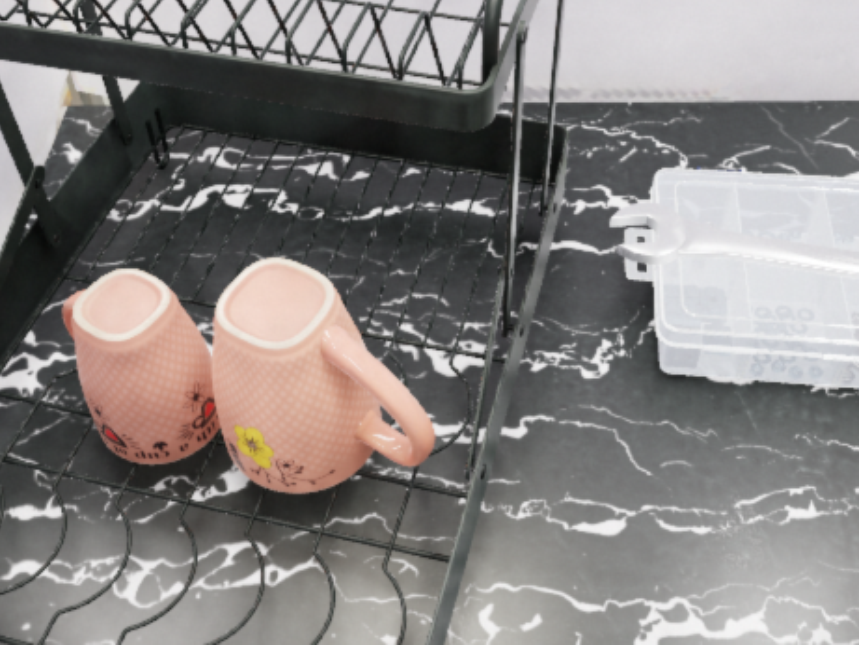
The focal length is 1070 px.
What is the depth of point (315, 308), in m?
0.482
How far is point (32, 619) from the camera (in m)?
0.524
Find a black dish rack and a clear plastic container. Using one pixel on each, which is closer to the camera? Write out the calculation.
Black dish rack: pixel (164, 103), depth ≈ 73.0 cm
Clear plastic container: pixel (710, 323), depth ≈ 57.3 cm
Compare the depths: 57.3 < 73.0
Answer: clear plastic container
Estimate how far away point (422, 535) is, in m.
0.546
